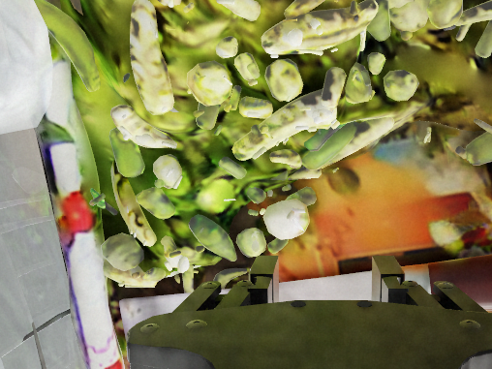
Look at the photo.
the round vegetable slice at <287, 214> width	2.7 cm.
lens-to-cream pepper strip at <129, 201> distance	32.4 cm.
